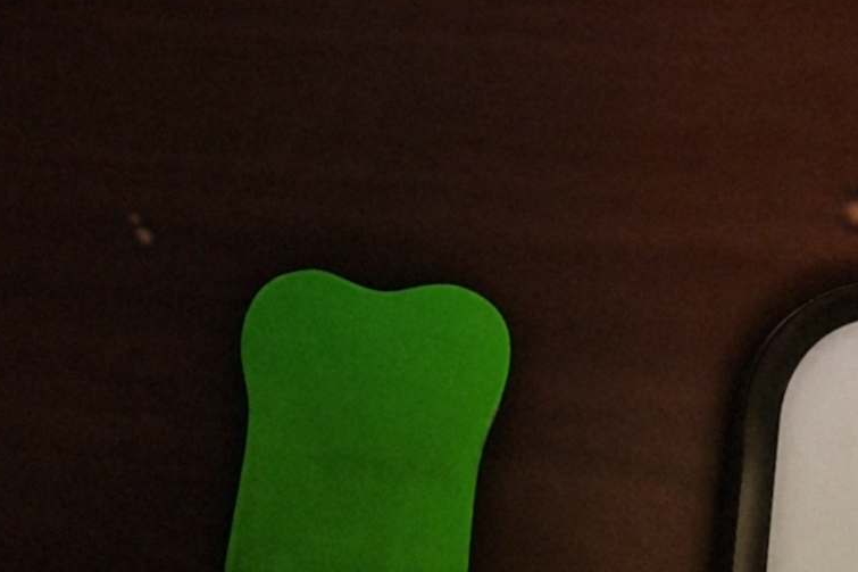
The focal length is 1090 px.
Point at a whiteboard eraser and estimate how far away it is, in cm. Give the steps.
Position in the image: (403, 367)
Edges: (248, 419), (488, 436)
Span in pixels = √((488 - 248)² + (436 - 419)²) = 241 px
Physical span ≈ 3.4 cm
Depth = focal length × physical span / span in pixels = 1090 × 3.4 / 241 = 15.4 cm
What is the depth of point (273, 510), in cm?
15.0
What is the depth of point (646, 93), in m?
0.19
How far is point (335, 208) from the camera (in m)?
0.18
